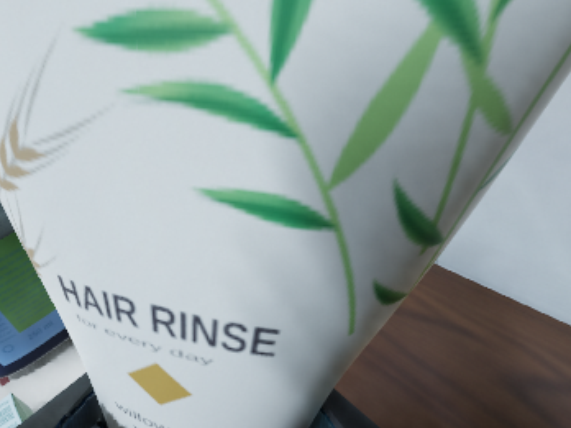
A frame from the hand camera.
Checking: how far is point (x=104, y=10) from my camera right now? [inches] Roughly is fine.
1 inch, roughly.
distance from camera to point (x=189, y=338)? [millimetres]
Somewhere near 41 millimetres.
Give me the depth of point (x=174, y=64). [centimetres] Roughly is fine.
Close to 3 centimetres.
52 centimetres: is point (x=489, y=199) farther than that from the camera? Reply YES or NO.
NO.
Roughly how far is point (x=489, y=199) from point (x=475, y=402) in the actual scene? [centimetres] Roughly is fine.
Best guess: 17 centimetres.
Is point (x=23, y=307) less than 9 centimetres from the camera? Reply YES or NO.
NO.
